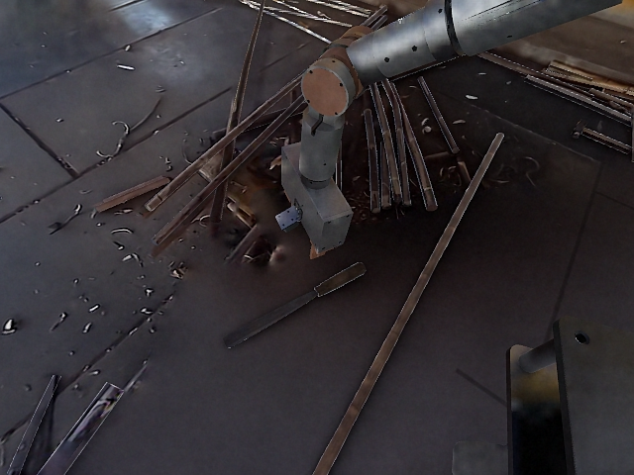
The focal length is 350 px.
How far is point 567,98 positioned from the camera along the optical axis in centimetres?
116.9

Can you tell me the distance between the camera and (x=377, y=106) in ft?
3.417

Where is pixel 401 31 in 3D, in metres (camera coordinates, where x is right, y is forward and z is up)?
(0.075, 0.307, 0.183)

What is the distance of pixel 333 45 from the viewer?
35.8 cm

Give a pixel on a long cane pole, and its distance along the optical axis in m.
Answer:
(164,194), 0.801 m

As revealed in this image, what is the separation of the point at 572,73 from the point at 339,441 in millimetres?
1397

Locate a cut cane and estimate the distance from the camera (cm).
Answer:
[446, 135], 102.9 cm

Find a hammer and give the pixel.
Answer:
[581, 127]

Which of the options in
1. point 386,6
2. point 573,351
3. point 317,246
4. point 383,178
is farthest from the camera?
point 386,6

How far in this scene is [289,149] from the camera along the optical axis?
0.502m

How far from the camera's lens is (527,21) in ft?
0.818

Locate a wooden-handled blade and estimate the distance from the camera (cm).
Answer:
(229,342), 67.5 cm

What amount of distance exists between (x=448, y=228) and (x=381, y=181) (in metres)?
0.209

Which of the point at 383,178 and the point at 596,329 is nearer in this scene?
the point at 596,329

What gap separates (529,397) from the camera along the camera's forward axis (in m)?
0.364

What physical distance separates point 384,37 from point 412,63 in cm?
3.5

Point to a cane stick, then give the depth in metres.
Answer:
[327, 455], 0.563 metres

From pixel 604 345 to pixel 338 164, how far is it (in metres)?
0.714

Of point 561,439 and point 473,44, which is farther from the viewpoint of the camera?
point 561,439

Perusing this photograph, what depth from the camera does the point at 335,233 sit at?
479 millimetres

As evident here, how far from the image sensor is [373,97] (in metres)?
1.070

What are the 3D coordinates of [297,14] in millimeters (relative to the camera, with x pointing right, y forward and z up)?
(-80, 1438, 931)
